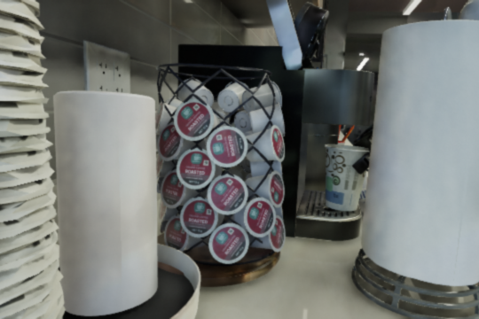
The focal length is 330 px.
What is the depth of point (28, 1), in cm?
19.6
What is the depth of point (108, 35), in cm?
60.1
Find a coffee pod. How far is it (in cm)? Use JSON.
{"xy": [275, 179], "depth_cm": 45.8}
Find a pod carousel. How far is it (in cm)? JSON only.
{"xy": [187, 136], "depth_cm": 39.9}
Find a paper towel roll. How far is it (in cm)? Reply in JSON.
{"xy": [440, 231], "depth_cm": 36.5}
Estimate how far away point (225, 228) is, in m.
0.424
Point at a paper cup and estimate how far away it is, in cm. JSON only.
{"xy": [344, 191], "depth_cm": 60.9}
